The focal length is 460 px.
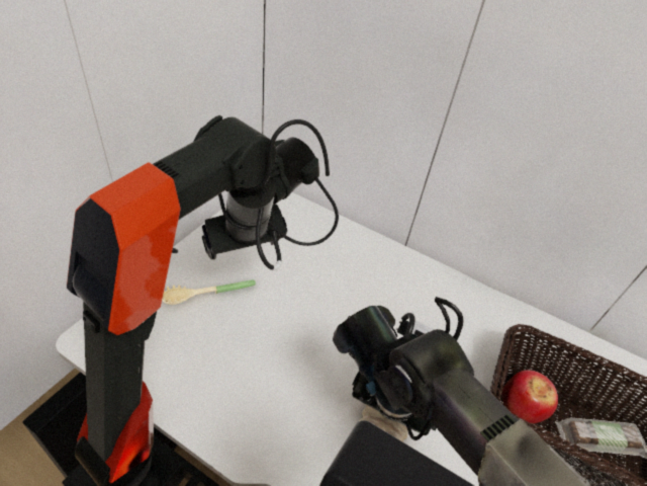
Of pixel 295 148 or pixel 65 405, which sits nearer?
pixel 295 148

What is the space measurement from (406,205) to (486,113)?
260 millimetres

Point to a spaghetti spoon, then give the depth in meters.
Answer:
[172,298], 0.860 meters

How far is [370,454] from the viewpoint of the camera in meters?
0.26

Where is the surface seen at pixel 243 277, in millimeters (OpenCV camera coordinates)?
(-160, 69, 917)

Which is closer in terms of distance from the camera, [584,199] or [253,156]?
[253,156]

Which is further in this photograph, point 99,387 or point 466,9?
point 466,9

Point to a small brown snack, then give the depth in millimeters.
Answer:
(590, 440), 700 millimeters

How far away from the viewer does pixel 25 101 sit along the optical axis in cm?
57.7

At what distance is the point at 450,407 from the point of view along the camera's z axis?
39.9cm

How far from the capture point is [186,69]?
78.4 centimetres

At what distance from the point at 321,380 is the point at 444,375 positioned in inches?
15.20

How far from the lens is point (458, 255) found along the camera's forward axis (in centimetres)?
97.3

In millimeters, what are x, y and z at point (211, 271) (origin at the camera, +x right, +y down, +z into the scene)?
(-223, 58, 920)

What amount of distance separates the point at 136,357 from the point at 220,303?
1.149 feet

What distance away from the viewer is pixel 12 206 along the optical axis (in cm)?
62.1

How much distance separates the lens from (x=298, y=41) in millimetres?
891

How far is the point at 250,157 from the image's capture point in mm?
480

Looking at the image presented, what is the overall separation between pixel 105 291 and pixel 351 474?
301mm
